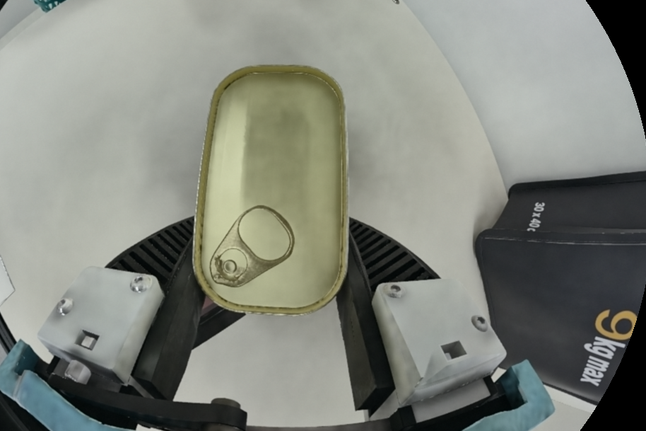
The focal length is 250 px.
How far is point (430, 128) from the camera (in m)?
0.23
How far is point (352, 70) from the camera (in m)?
0.21
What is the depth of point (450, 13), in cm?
20.7
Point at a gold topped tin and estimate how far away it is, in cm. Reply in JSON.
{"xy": [286, 231], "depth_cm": 8.9}
